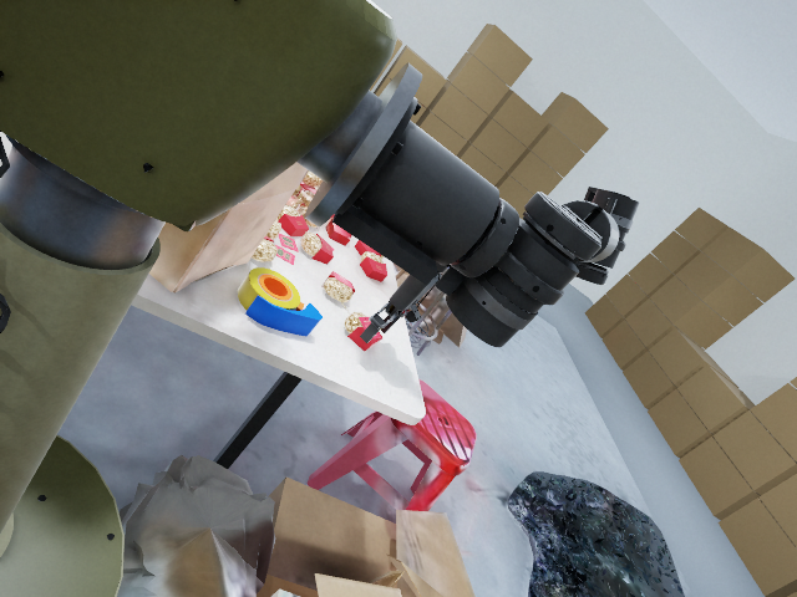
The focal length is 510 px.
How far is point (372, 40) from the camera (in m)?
0.361
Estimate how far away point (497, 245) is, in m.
0.476
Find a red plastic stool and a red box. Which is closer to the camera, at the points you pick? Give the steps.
Red plastic stool: pixel (381, 432), depth ≈ 161.8 cm
Red box: pixel (315, 248), depth ≈ 128.7 cm
Comparison: 128.7 < 161.8
Closer: red box
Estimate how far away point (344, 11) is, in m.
0.340
